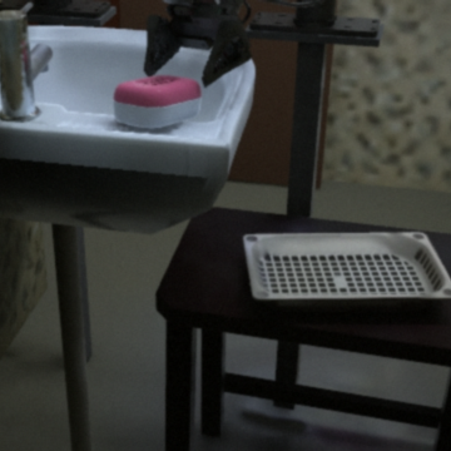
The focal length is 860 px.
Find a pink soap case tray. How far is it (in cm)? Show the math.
Pixel: (128, 92)
Endpoints: (115, 91), (201, 91)
Apparent size = 201 - 115 = 86 px
Physical size ≈ 11.4 cm
Distance from the camera = focal length · physical size / apparent size = 860 · 11.4 / 86 = 114.0 cm
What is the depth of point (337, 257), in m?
1.312
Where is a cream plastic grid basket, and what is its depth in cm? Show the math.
Pixel: (383, 279)
Endpoints: (248, 273), (445, 271)
Apparent size = √((445 - 248)² + (273 - 271)²) = 197 px
Physical size ≈ 27.8 cm
Distance from the camera = focal length · physical size / apparent size = 860 · 27.8 / 197 = 121.4 cm
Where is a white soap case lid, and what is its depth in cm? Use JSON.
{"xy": [184, 108], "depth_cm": 107.8}
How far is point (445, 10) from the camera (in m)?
2.292
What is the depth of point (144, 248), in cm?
232.8
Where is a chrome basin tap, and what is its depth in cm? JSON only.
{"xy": [19, 97], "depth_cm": 107.6}
